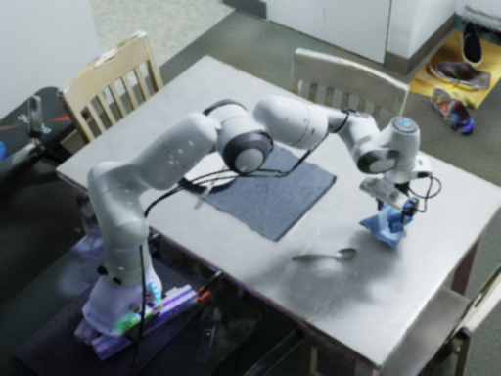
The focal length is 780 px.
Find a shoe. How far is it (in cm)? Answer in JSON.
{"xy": [460, 70], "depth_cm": 388.6}
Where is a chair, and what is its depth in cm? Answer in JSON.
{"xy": [120, 60], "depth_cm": 273.7}
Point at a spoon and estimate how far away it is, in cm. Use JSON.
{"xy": [345, 255], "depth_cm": 221.1}
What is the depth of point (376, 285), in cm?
213.9
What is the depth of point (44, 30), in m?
3.35
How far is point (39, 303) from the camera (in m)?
2.17
